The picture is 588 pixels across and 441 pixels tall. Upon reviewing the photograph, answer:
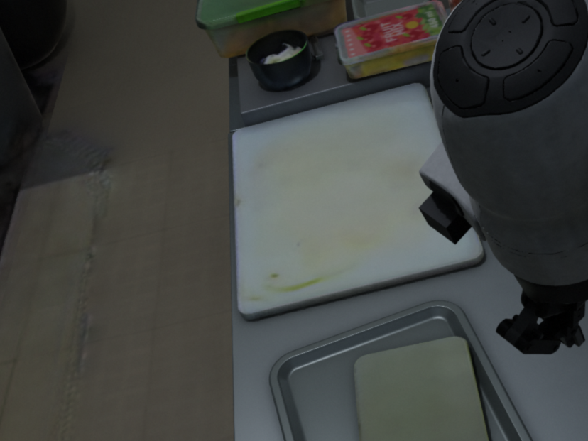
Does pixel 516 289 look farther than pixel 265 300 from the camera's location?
No

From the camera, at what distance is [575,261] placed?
0.452 m

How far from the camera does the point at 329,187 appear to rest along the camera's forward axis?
3.816 ft

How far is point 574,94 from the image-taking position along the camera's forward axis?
0.344 m

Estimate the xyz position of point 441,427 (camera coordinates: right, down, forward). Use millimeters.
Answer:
(147, 207, 826)

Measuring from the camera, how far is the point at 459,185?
0.499 m

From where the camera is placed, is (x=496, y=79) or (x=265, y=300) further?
(x=265, y=300)

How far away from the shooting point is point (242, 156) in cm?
127.2

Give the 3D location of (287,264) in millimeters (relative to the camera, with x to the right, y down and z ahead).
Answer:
(-8, 56, 1069)

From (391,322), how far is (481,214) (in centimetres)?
51.7

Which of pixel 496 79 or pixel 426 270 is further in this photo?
pixel 426 270

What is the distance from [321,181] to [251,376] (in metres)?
0.329

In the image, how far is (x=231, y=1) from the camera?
143.1 cm

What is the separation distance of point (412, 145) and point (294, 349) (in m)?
0.369

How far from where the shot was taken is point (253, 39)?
1421 mm

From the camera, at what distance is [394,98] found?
128.2cm

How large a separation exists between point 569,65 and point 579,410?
1.855ft
